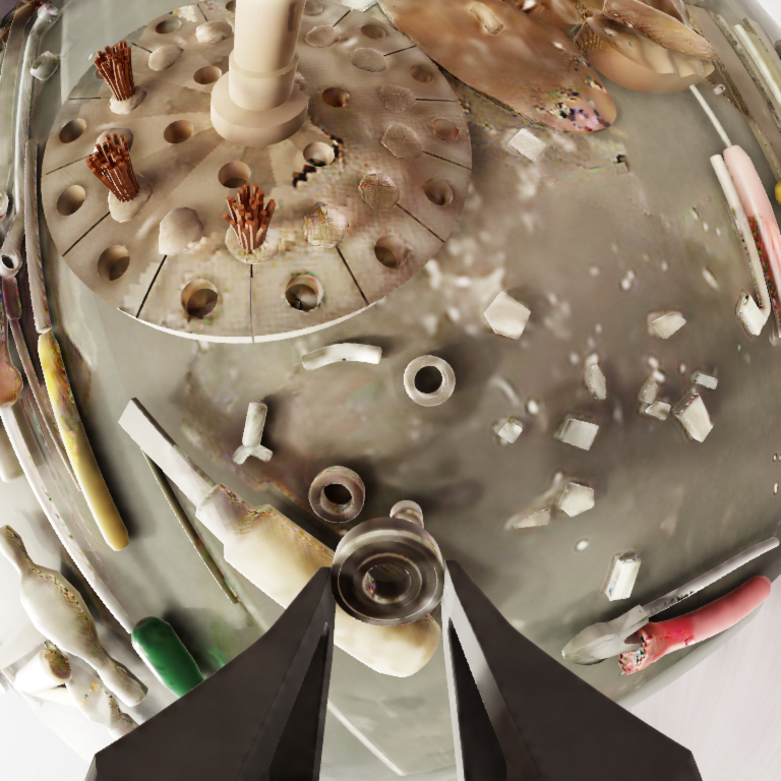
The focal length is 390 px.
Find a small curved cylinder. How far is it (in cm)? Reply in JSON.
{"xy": [337, 352], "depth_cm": 12.3}
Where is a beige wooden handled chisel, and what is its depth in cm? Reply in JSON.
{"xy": [263, 548], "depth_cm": 11.1}
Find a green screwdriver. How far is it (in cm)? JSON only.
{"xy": [160, 657], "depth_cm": 12.7}
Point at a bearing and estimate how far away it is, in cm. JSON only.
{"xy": [414, 603], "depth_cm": 9.2}
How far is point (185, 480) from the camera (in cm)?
11.9
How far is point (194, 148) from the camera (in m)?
0.081
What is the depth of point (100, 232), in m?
0.073
